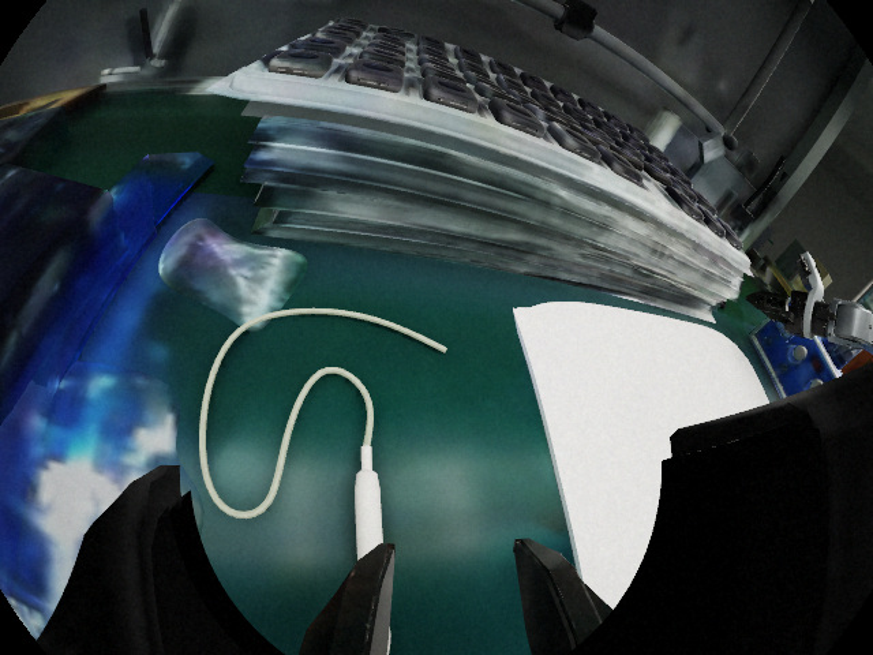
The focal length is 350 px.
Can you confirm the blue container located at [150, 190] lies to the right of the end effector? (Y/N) N.
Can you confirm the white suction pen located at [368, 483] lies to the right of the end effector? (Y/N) N.
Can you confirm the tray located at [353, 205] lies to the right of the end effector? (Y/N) N.
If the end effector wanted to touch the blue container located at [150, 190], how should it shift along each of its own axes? 25.0 cm to the left, 17.2 cm up, 13.6 cm forward.
